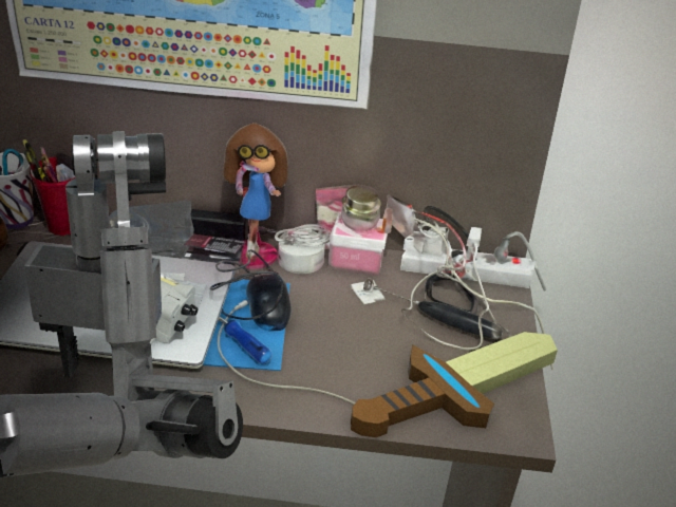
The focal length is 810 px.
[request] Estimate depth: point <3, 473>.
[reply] about 64 centimetres
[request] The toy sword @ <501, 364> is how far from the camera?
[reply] about 122 centimetres
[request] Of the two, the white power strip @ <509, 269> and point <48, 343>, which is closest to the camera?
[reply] point <48, 343>
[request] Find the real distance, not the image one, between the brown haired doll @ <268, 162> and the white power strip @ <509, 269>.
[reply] about 46 centimetres
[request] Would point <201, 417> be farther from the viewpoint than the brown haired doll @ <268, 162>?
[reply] no
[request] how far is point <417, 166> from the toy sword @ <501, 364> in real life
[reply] about 38 centimetres
